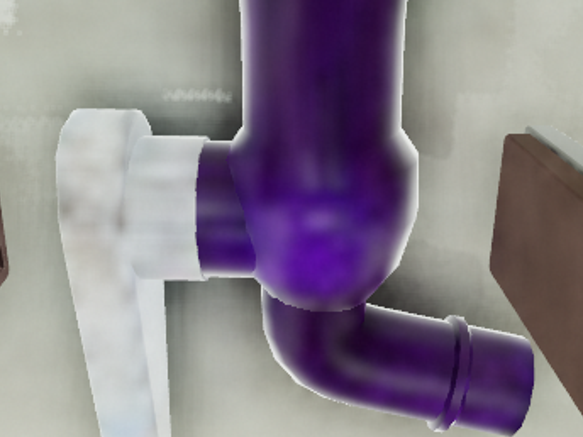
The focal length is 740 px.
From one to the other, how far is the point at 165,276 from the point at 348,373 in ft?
0.102

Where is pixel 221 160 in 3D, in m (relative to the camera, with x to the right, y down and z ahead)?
(-0.010, -0.008, 0.104)

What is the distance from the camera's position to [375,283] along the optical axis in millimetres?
106

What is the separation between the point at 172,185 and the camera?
0.334 feet

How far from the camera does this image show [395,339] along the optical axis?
0.113 metres

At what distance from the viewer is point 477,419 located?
0.114 m

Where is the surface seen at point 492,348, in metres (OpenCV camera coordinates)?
(0.031, 0.020, 0.115)

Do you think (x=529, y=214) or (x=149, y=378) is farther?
(x=149, y=378)

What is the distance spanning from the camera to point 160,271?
106mm

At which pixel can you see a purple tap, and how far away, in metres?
[188, 202], 0.101 metres

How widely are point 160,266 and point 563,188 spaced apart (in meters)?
0.056

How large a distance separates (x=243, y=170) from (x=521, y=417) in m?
0.057

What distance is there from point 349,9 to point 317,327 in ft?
0.149

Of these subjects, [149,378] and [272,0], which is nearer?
[272,0]

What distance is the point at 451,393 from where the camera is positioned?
111mm

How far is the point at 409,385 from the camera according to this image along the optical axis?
11.2 centimetres

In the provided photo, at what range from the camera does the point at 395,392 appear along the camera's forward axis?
11.2 centimetres
